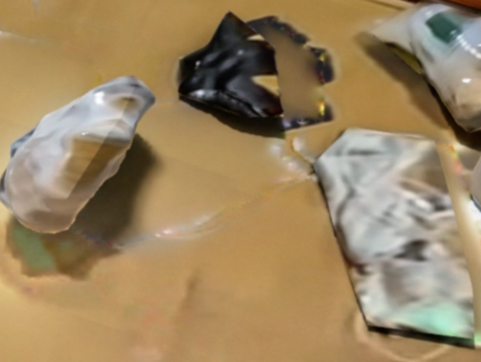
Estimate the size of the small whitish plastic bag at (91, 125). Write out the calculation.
Actual span ~ 19.8 cm
Edge pixels: (14, 215), (134, 76)
Apparent span = sqrt((134 - 14)**2 + (215 - 76)**2) = 184 px
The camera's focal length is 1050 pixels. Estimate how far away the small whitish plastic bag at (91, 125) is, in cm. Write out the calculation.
Distance from the camera = focal length * actual span / apparent span = 1050 * 19.8 / 184 = 113.0 cm
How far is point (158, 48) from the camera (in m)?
1.292
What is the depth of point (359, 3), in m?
1.362
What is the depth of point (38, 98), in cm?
123.8
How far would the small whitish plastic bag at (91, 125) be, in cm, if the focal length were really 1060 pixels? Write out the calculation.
Distance from the camera = focal length * actual span / apparent span = 1060 * 19.8 / 184 = 114.1 cm
